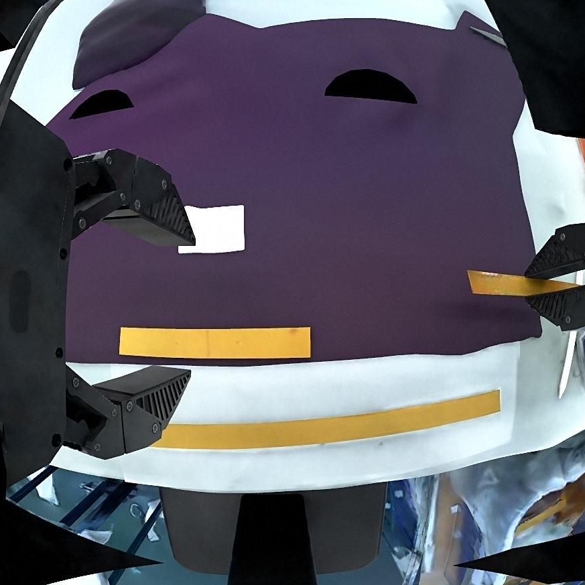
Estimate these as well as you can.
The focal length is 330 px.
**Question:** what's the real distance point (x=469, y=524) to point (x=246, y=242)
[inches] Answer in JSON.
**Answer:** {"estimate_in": 32.2}

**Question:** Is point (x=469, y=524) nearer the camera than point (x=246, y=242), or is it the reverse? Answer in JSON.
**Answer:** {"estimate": "point (x=246, y=242)"}

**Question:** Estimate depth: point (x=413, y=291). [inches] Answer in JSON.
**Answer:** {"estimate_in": 10.9}

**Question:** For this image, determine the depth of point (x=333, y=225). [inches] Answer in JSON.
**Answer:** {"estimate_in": 10.9}

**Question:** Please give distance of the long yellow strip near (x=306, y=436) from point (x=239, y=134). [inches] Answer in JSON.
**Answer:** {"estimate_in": 10.9}

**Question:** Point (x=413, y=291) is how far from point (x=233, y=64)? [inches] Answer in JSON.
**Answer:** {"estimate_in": 11.1}

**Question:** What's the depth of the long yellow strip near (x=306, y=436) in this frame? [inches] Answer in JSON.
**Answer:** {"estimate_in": 10.5}

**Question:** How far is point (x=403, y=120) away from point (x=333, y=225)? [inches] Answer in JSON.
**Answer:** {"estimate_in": 5.3}

